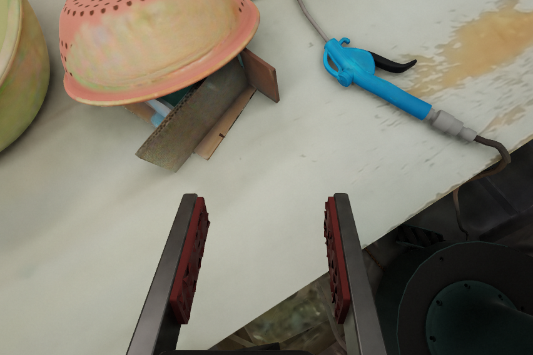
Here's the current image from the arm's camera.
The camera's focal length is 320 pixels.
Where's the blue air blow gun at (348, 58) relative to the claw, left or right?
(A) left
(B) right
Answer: (B)
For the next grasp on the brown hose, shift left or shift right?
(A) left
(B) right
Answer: (B)
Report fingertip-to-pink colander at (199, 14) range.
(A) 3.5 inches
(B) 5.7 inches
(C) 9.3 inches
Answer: (C)
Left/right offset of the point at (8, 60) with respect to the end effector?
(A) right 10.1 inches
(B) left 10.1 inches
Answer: (B)
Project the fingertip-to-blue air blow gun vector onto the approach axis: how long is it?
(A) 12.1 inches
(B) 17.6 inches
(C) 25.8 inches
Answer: (A)
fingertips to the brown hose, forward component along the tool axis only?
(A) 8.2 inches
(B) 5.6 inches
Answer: (A)
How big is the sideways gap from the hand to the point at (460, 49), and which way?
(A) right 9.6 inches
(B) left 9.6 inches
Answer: (A)
